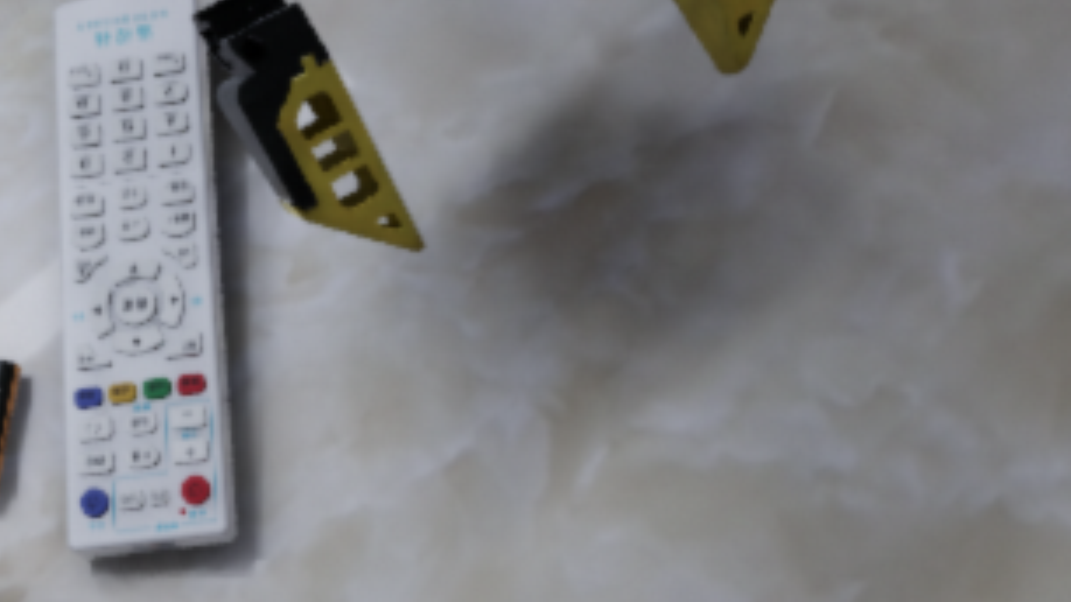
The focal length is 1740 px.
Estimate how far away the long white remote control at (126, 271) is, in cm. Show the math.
Real size: about 5.0 cm
Opposite edges: (60, 276), (220, 266)
Size in the image = sqrt((220 - 60)^2 + (276 - 266)^2) = 160 px
Depth = focal length * real size / size in the image = 1740 * 5.0 / 160 = 54.4 cm
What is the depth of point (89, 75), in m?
0.554
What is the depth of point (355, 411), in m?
0.518
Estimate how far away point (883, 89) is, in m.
0.529
